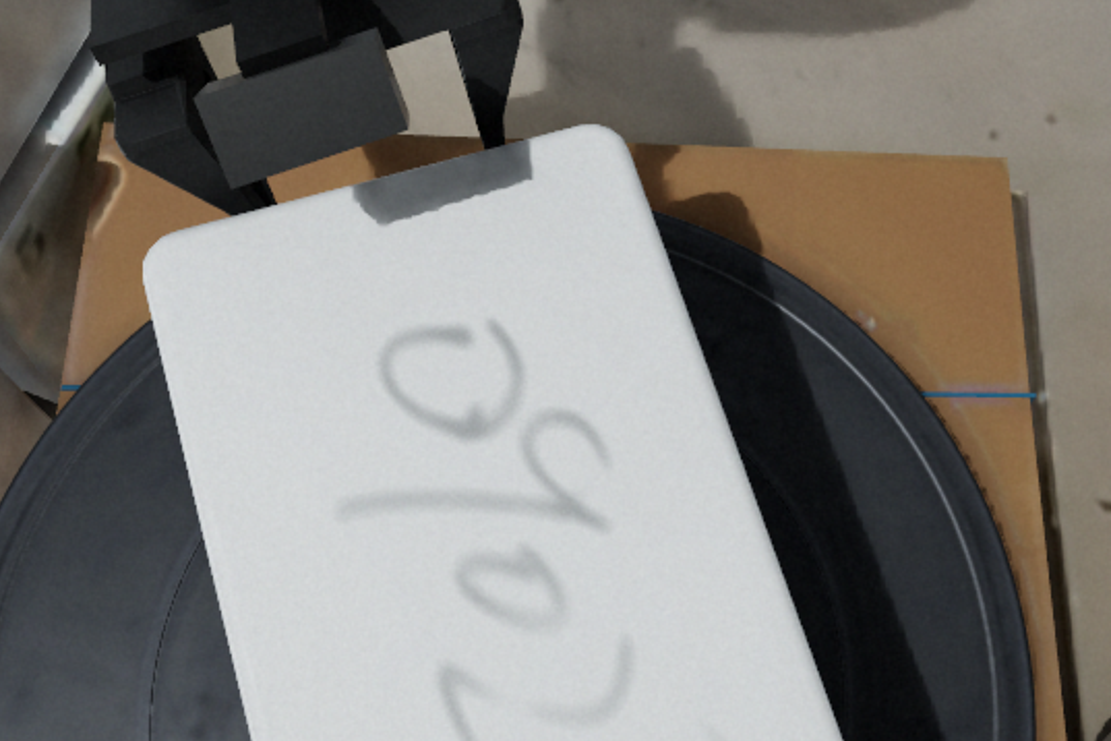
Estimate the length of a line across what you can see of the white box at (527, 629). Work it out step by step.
Physical size ≈ 14.2 cm
Edges: (244, 704), (779, 564)
Apparent size = √((779 − 244)² + (704 − 564)²) = 553 px
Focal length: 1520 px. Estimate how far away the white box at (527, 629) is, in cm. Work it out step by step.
Distance = focal length × physical size ÷ apparent size = 1520 × 14.2 ÷ 553 = 39.0 cm
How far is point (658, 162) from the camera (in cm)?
66.5
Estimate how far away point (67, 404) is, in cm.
58.1
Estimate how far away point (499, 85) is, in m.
0.443
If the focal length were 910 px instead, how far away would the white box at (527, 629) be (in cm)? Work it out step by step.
Distance = focal length × physical size ÷ apparent size = 910 × 14.2 ÷ 553 = 23.4 cm
